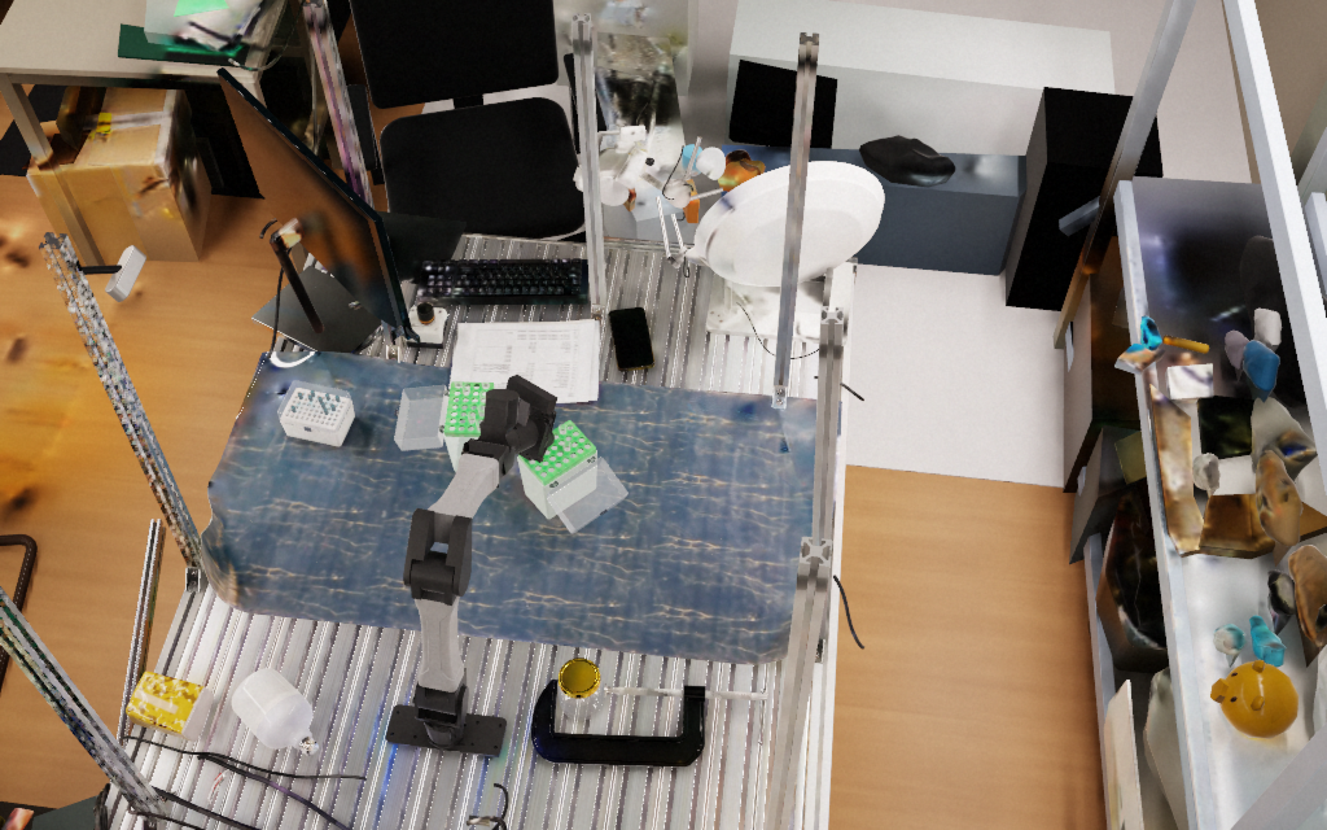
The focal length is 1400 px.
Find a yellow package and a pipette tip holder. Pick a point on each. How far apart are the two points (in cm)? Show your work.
Yellow package: at (174, 716), depth ≈ 236.7 cm
Pipette tip holder: at (576, 502), depth ≈ 259.6 cm
Difference across the image ≈ 75.0 cm
Depth difference = 259.6 − 236.7 = 22.9 cm
Total distance = √(difference across the image² + depth difference²) = √(75.0² + 22.9²) = 78.4 cm
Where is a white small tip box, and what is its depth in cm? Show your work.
Pixel: (306, 413)
Edge pixels: (280, 405), (352, 420)
Size in the image = √((352 − 280)² + (420 − 405)²) = 74 px
Physical size ≈ 14.2 cm
Distance from the camera = focal length × physical size ÷ size in the image = 1400 × 14.2 ÷ 74 = 268.6 cm
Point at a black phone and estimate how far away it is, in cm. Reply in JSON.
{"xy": [638, 345], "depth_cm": 290.5}
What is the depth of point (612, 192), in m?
2.972
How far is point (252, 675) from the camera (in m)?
2.366
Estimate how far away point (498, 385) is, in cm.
284.9
